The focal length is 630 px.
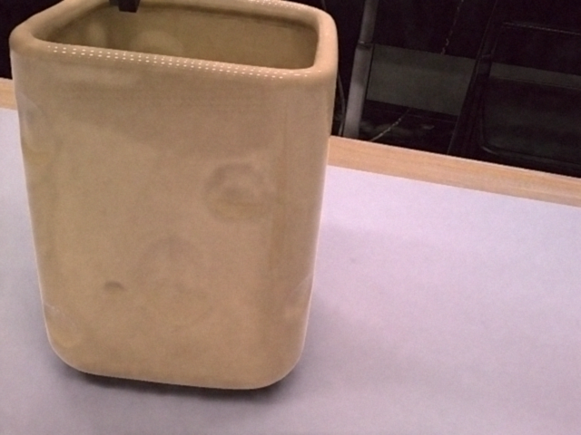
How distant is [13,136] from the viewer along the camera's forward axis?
1.188ft

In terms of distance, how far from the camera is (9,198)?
0.991ft

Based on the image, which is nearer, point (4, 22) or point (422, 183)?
point (422, 183)

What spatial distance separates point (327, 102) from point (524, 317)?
151 millimetres

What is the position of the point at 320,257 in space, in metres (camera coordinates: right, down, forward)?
(0.014, 0.018, 0.283)

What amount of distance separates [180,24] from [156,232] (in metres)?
0.087

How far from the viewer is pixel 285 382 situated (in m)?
0.214

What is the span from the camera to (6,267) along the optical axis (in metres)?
0.255

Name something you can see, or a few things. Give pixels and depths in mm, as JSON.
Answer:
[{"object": "beige square cup", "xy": [181, 162], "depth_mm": 156}]

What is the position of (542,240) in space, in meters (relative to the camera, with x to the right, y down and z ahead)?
(0.126, 0.012, 0.316)

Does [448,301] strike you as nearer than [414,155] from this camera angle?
Yes

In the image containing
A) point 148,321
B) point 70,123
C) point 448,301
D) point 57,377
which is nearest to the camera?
point 70,123

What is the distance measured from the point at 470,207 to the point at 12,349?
0.235 meters

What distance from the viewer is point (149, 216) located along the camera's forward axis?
0.538 feet

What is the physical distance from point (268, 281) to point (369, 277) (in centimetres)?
10.7

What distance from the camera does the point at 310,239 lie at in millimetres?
176

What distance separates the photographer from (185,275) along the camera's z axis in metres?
0.175

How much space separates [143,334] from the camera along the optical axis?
7.27 inches
